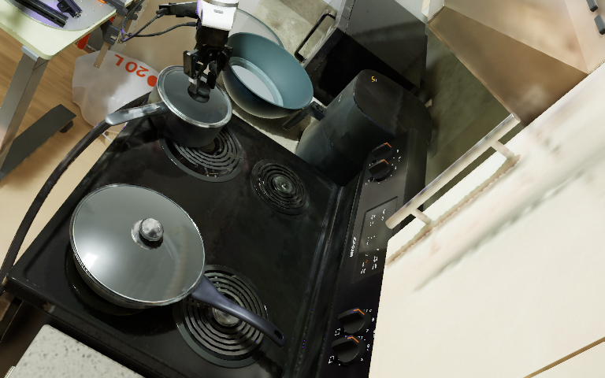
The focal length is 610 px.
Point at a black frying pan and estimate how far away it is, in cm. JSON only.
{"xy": [212, 298], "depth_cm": 116.4}
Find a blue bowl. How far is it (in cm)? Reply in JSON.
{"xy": [293, 72], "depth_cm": 188.2}
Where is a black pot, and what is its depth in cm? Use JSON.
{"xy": [160, 114], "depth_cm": 136.7}
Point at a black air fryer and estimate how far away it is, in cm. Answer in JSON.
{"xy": [343, 139], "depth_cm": 163.4}
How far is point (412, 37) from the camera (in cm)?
210.0
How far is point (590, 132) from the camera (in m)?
0.545
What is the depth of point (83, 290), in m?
1.099
